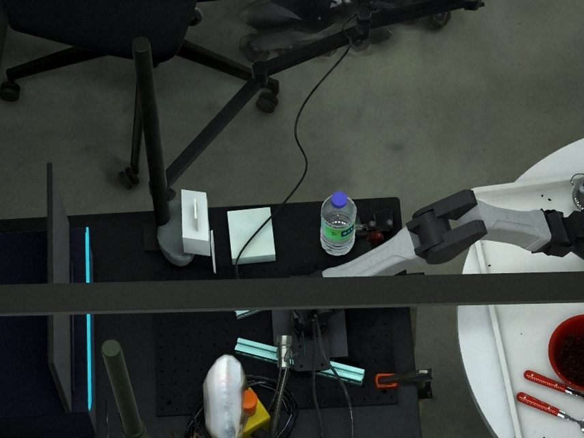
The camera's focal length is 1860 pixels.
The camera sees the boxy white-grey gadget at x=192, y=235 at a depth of 3.53 meters.
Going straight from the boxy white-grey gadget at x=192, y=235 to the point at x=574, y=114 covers 1.55 meters.
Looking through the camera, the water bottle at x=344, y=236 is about 3.58 meters away.
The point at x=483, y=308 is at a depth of 3.72 meters.
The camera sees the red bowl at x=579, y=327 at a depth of 3.66 meters.
